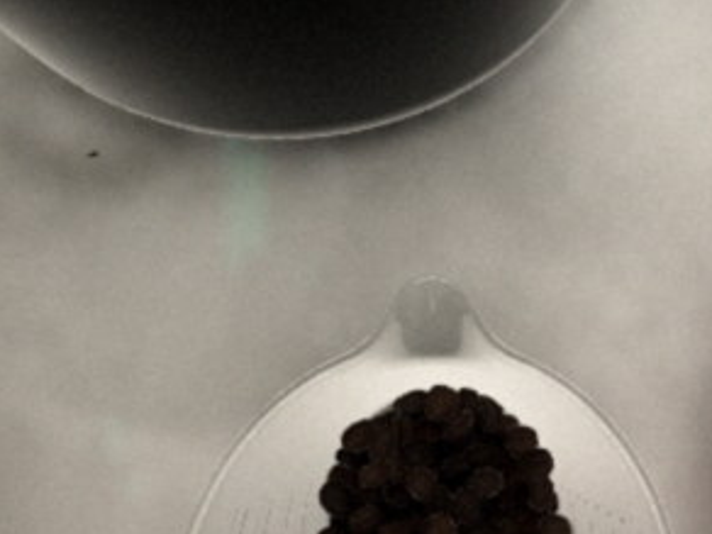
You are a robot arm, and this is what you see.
- What's the straight distance from the point at (x=669, y=52) over to the point at (x=405, y=59)?
[A] 713mm [B] 119mm [C] 393mm [D] 217mm
- B
- What's the depth of the point at (x=491, y=157) in this frame?
[A] 198mm [B] 326mm
- A
- what is distance between the point at (x=491, y=157) and the point at (x=98, y=149)
[A] 31mm [B] 142mm [C] 51mm [D] 85mm
- B
- What's the 3D distance the point at (x=464, y=184) to the point at (x=13, y=291)?
[A] 320mm [B] 155mm
- B
- Is the point at (x=13, y=291) in front of the point at (x=405, y=59), as seen from the camera?
[A] Yes [B] No
- B
